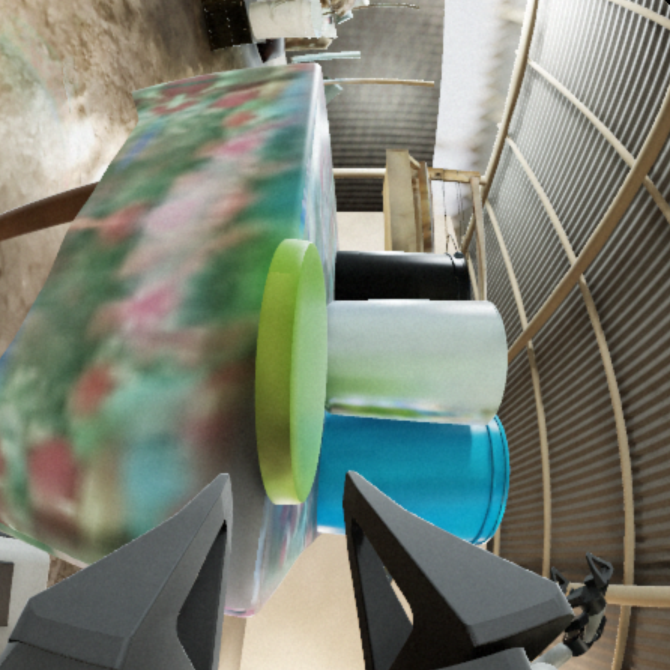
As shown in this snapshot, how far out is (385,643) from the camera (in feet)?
0.225

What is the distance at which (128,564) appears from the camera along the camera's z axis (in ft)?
0.146

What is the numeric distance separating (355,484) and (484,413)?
0.920 feet

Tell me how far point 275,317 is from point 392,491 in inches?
11.87

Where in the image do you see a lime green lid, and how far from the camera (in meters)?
(283, 365), 0.124 meters

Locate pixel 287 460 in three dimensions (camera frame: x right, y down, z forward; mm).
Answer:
(-17, 46, 129)

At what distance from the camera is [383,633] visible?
0.071 metres

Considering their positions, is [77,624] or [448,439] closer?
[77,624]

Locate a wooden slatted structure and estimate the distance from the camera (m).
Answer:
(409, 187), 0.742 m

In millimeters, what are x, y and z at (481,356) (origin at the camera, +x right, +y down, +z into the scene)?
(135, 18, 317)

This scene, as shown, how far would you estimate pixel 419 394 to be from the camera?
32.8 centimetres

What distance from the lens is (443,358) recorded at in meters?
0.321

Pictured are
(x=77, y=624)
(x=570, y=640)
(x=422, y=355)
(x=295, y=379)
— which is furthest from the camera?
(x=570, y=640)

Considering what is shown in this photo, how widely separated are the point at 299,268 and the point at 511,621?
130mm

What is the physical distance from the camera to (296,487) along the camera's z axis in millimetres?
141

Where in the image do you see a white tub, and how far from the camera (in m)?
(433,356), 0.322 m

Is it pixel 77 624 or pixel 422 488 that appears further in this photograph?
pixel 422 488

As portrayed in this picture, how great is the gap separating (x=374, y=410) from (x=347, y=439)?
6.6cm

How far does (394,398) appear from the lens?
13.14 inches

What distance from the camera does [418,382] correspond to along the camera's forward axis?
0.324 m
